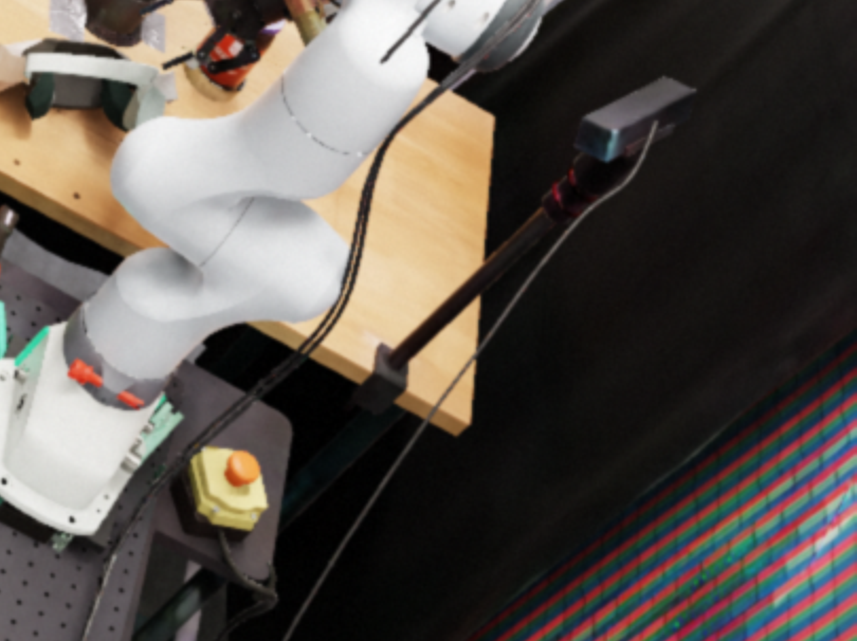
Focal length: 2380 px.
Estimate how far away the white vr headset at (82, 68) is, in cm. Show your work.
Real span ≈ 8.4 cm
Endpoints: (77, 109), (86, 42)
Span in pixels = √((86 - 77)² + (109 - 42)²) = 68 px
Depth = focal length × real span / span in pixels = 2380 × 8.4 / 68 = 294.0 cm
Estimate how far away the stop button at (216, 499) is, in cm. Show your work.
Real span ≈ 9.8 cm
Endpoints: (210, 539), (225, 448)
Span in pixels = √((225 - 210)² + (539 - 448)²) = 92 px
Depth = focal length × real span / span in pixels = 2380 × 9.8 / 92 = 253.5 cm
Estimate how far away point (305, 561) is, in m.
3.449
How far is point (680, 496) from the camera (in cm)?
289.0
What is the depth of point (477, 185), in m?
3.197
